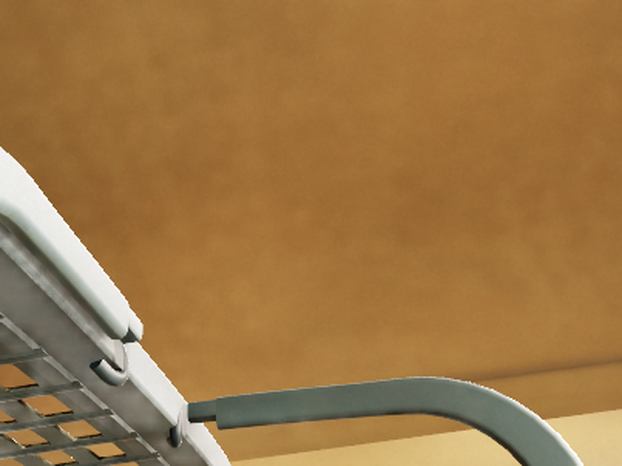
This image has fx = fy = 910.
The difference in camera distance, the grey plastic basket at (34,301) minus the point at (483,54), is -12.7 cm.
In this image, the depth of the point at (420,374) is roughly 65.7 cm.
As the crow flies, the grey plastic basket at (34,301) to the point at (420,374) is 43.5 cm.
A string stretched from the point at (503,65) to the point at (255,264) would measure 18.4 cm.
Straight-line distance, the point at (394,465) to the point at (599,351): 20.1 cm.
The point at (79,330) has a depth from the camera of 28.3 cm.
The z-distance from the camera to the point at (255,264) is 50.7 cm.
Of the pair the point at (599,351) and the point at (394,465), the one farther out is the point at (394,465).
